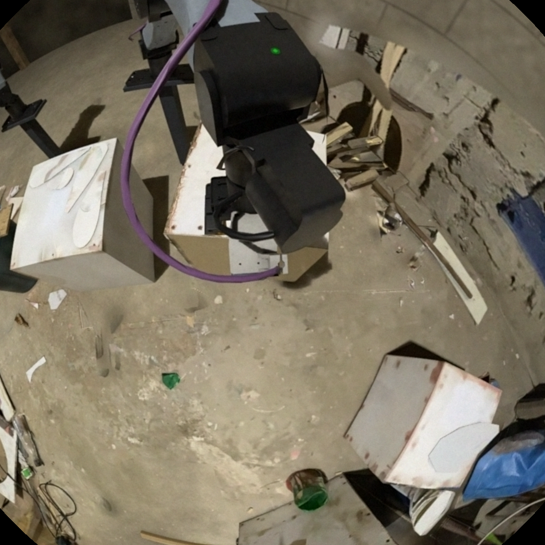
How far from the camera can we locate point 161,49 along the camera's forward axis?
33.3 cm

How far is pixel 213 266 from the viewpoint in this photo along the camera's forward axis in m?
0.640

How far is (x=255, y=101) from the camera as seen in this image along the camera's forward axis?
0.414ft

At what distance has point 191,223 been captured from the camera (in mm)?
439

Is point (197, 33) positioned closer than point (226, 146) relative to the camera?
Yes

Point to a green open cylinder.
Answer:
(306, 479)

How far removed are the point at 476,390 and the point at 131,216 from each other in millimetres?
730

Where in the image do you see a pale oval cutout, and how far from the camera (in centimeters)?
(459, 442), 37.8 centimeters

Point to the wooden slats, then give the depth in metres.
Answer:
(364,170), 0.807 metres

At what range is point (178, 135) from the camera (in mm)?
648

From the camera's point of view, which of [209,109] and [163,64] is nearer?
[209,109]

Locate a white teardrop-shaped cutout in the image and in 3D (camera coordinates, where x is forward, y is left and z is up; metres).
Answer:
(90, 201), at (0.414, 0.386, 0.149)

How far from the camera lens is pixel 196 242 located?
46.5 cm

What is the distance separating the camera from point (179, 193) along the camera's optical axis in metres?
0.450

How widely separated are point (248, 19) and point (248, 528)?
3.529 feet

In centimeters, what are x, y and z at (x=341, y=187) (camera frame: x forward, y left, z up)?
(15.1, -4.5, 5.5)

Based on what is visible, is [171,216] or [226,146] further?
[171,216]

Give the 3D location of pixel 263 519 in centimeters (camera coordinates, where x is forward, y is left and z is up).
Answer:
(52.4, 2.7, -80.8)

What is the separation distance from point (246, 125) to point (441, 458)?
2.338ft

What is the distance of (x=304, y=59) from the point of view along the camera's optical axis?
0.385ft

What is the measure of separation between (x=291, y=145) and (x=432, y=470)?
2.268 feet
